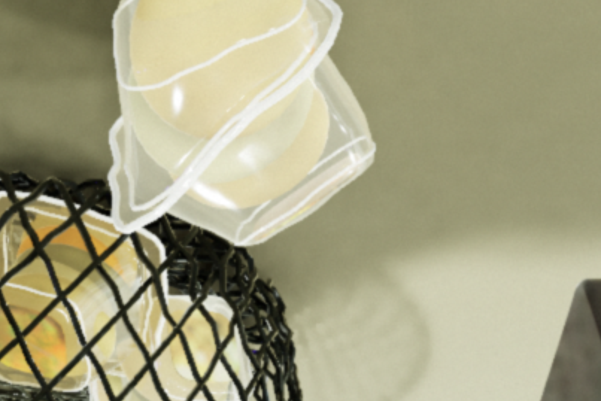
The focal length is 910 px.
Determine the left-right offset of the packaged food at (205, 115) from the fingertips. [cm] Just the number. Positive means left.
0.4
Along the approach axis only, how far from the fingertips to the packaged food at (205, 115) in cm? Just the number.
3.2
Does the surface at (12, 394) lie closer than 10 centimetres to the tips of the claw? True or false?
false
